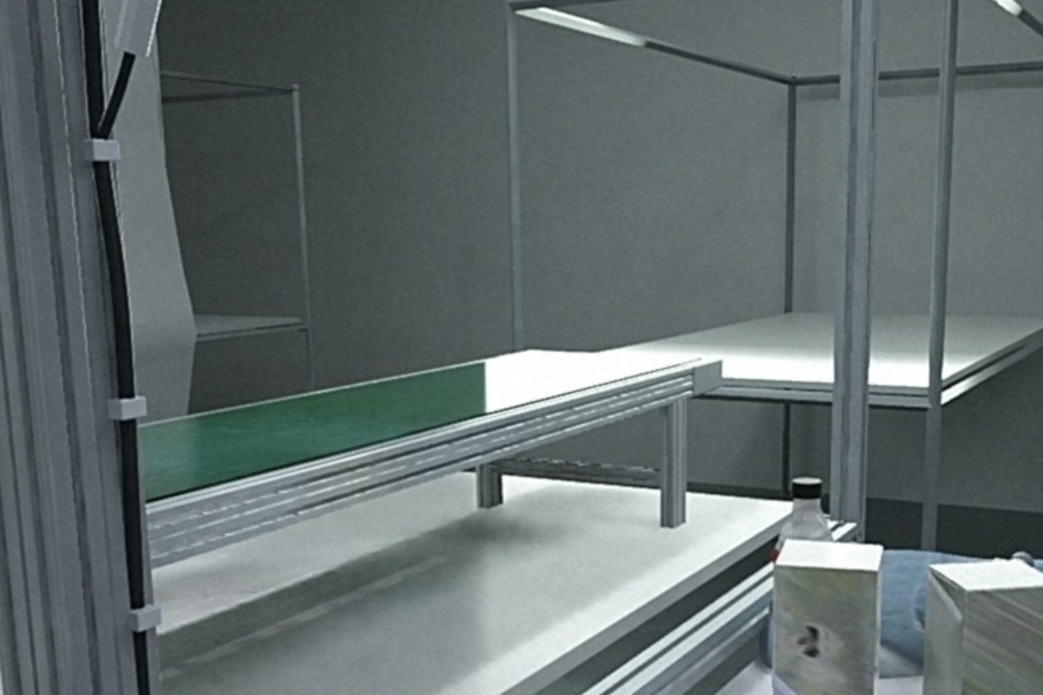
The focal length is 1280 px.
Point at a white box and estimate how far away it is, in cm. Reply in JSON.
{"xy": [823, 646], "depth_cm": 115.4}
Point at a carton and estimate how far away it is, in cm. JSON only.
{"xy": [994, 679], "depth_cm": 115.4}
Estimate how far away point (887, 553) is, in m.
1.443
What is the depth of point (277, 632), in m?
1.225
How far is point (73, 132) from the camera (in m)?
0.609
